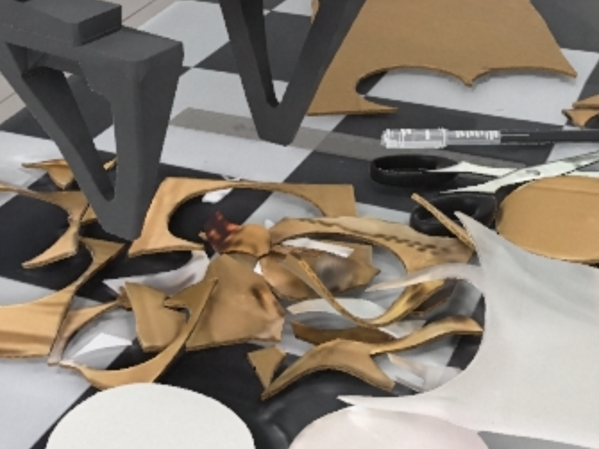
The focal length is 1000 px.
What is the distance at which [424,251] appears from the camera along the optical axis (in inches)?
18.92

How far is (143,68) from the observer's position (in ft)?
0.878

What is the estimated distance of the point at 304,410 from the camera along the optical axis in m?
0.383

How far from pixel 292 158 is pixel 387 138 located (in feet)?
0.180

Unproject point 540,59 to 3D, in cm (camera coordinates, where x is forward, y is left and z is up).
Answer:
(70.5, -16.3, 11.0)

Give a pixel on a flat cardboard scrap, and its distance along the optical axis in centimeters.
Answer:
(229, 322), 42.9 centimeters

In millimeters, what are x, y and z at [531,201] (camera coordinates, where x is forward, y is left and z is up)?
(524, -119, 11)

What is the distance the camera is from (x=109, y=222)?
0.328 metres

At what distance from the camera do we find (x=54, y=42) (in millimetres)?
278

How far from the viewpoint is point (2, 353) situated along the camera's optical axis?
40.3 cm

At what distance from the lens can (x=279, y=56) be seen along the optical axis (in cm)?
72.8

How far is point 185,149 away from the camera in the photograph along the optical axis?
590 mm

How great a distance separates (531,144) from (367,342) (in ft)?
0.763
